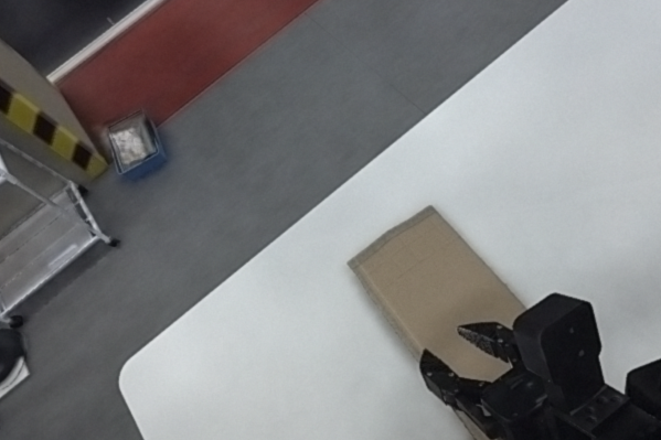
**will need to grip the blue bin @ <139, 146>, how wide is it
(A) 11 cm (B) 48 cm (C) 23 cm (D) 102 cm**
(C) 23 cm

